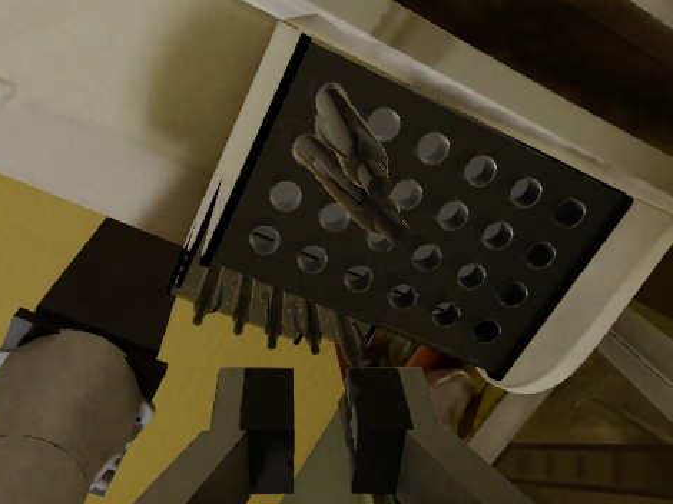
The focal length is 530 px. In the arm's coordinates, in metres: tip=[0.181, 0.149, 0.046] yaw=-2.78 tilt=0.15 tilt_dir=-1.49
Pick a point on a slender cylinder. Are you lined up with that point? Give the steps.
Slender cylinder: at (373, 159)
Where the gripper would land: (292, 222)
Offset right in the image: about 0.012 m
Offset up in the image: about 0.044 m
Image right, in the arm's axes = (cos(yaw), sin(yaw)) = (cos(-2.78), sin(-2.78)) = (-0.935, -0.354)
Image up, in the arm's axes = (-sin(yaw), cos(yaw)) = (0.354, -0.935)
Move = offset right * image right + offset up * image up = 0.012 * (-0.935, -0.354) + 0.044 * (0.354, -0.935) = (0.004, -0.045) m
New position = tip + move = (0.181, 0.149) + (0.004, -0.045) = (0.185, 0.104) m
Length of the move = sqrt(0.004^2 + (-0.045)^2) = 0.045 m
Lined up (within 0.02 m)? 0.045 >= 0.02, so no
